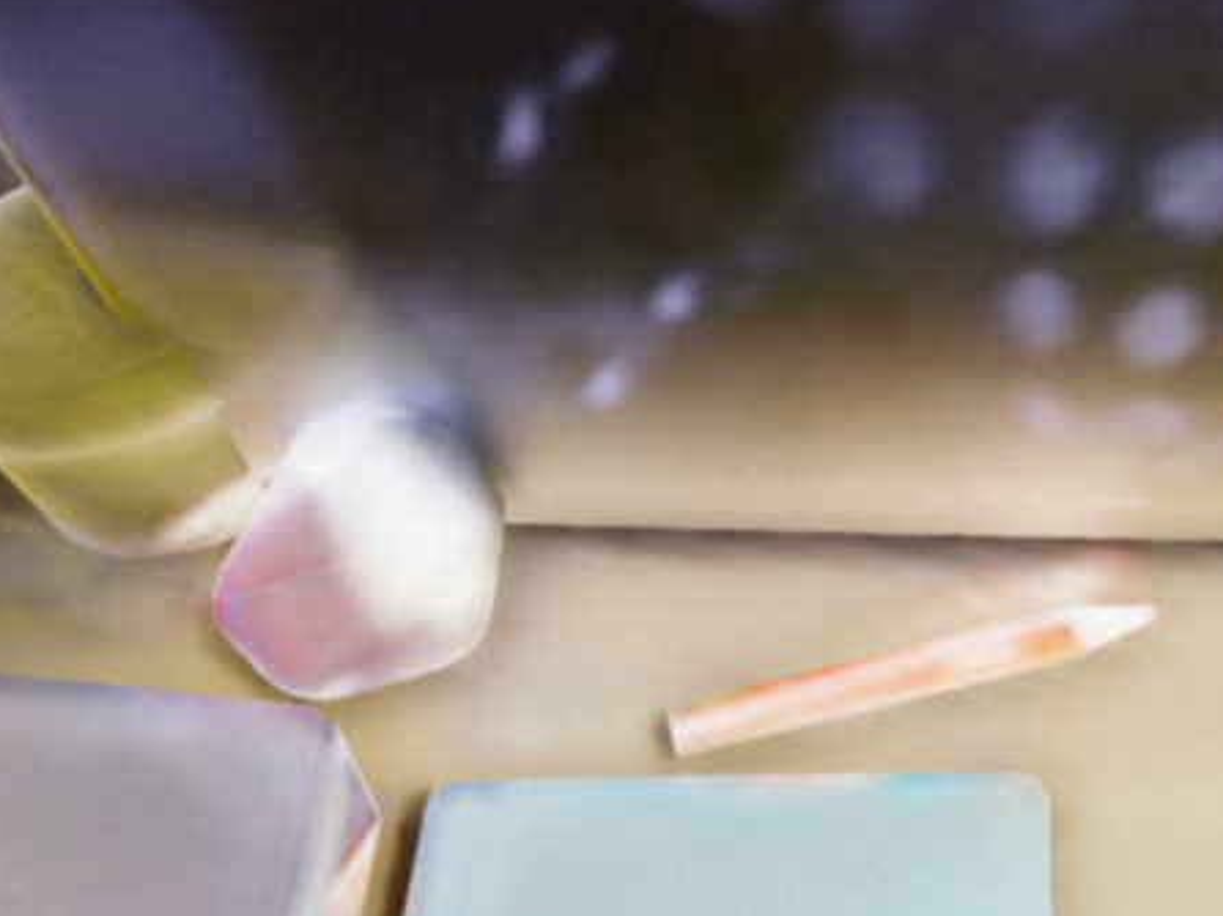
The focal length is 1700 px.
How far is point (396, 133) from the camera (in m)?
0.187
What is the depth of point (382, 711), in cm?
26.6
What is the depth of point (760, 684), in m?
0.256
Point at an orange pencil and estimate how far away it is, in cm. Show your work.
Pixel: (780, 706)
Edge pixels: (672, 731), (1156, 611)
Apparent size = √((1156 − 672)² + (731 − 611)²) = 499 px
True size ≈ 7.5 cm
Distance from the camera = focal length × true size / apparent size = 1700 × 7.5 / 499 = 25.6 cm
